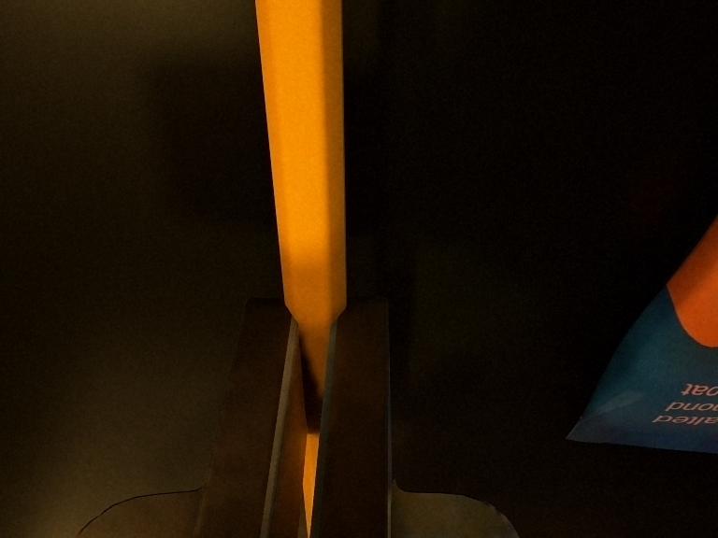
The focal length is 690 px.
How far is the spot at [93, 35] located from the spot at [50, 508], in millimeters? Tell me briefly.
Around 139 mm.

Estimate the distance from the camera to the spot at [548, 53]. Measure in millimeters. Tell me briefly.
Somewhere near 101 mm.

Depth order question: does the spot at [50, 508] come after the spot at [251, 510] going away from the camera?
yep

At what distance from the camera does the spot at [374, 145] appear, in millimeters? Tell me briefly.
111 mm from the camera.

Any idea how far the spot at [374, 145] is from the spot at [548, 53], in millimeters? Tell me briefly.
Around 29 mm.

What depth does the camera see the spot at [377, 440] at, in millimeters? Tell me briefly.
It's about 68 mm away.

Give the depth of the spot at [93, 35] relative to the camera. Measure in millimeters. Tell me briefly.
Its depth is about 99 mm.

